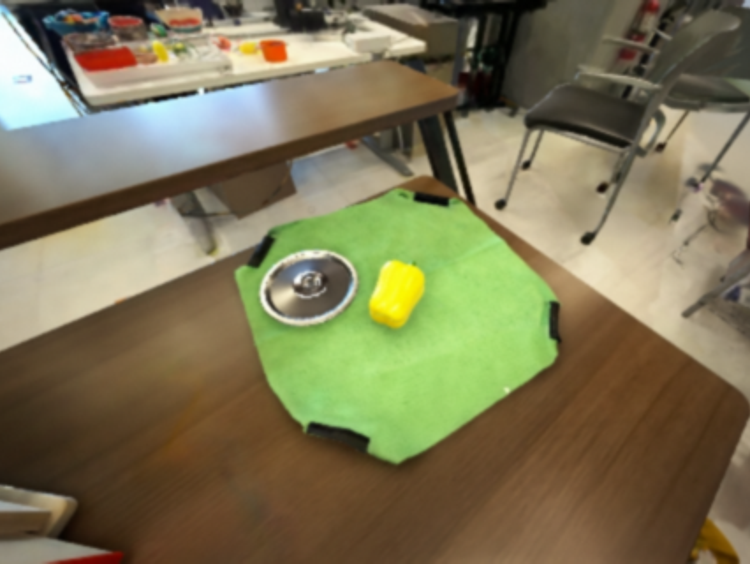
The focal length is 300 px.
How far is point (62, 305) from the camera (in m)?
1.069
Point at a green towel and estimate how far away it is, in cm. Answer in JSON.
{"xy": [481, 348], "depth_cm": 27.9}
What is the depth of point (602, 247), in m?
1.436
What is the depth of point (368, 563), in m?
0.186
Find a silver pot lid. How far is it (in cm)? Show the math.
Pixel: (331, 289)
Endpoints: (261, 288), (359, 288)
Apparent span = 359 − 261 = 98 px
Real span ≈ 9.8 cm
Depth = focal length × real span / apparent span = 300 × 9.8 / 98 = 30.0 cm
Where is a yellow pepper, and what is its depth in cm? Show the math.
Pixel: (391, 286)
Endpoints: (386, 324), (408, 264)
Apparent span = √((408 − 386)² + (324 − 264)²) = 64 px
Real span ≈ 5.9 cm
Depth = focal length × real span / apparent span = 300 × 5.9 / 64 = 27.7 cm
